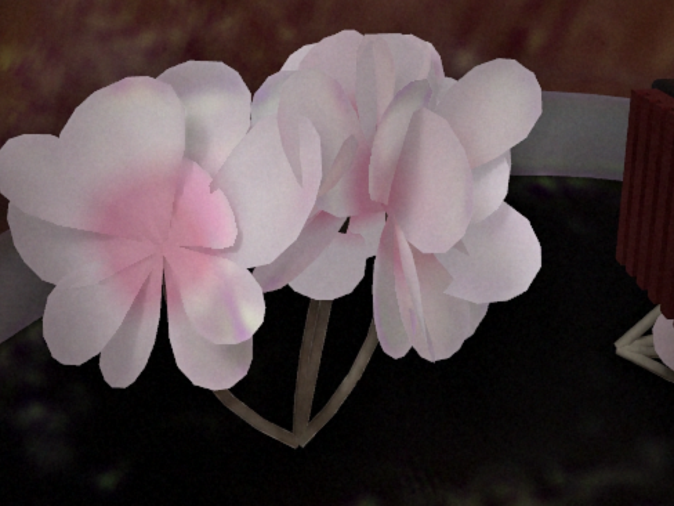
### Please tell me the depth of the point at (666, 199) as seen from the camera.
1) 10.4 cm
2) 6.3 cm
1)

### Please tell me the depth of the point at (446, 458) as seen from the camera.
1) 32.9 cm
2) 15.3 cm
2)

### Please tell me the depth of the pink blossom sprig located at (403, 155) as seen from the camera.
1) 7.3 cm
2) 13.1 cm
2)

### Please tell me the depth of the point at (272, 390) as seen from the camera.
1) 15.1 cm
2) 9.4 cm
1)

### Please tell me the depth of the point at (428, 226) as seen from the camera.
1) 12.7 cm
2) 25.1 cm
1)

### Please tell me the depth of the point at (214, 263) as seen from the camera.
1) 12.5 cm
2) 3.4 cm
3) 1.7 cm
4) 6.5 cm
1)

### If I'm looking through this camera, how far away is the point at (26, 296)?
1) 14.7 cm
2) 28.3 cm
1)

